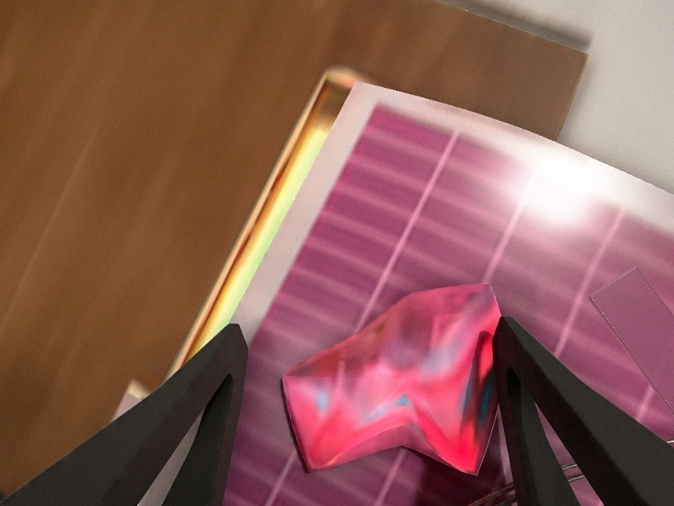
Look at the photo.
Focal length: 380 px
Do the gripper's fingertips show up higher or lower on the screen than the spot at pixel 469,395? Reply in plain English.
The gripper's fingertips are higher in the picture.
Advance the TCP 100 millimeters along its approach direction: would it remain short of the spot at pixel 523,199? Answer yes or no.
No
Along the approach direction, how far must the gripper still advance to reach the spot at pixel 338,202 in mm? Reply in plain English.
I'd say 42 millimeters.
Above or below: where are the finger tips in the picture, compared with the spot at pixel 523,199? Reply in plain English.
The finger tips appear below the spot at pixel 523,199 in the picture.
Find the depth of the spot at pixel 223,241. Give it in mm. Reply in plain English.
Somewhere near 138 millimeters.
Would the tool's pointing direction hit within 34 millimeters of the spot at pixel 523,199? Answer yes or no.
No
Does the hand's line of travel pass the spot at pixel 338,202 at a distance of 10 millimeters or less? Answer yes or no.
No
